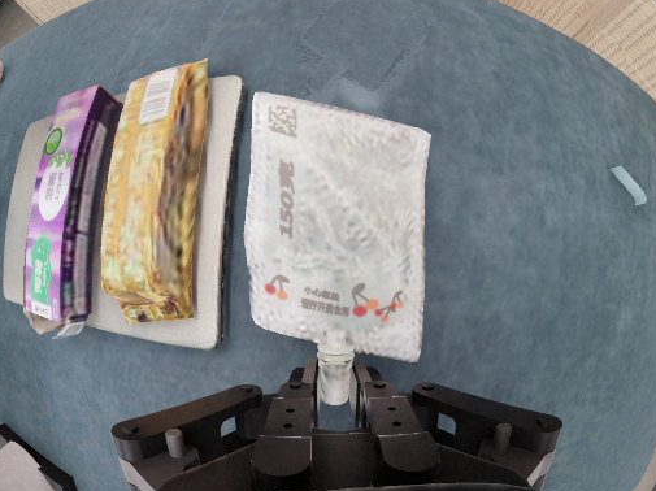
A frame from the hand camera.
The white spouted pouch at (324, 220) sits 123 mm from the camera.
The estimated depth of the golden yellow snack package at (166, 105) from the camera is 155 mm.
Measured from the camera, the spot at pixel (376, 312) sits behind the spot at pixel (178, 418) by 63 mm.
The purple box at (87, 130) lies at roughly 158 mm from the camera.
Of the spot at pixel (212, 327) and the spot at pixel (120, 217), the one in front from the camera's view is the spot at pixel (120, 217).
The camera is separated from the spot at pixel (322, 157) by 124 mm.
Along the camera's viewing axis, the spot at pixel (40, 134) is 197 mm out.
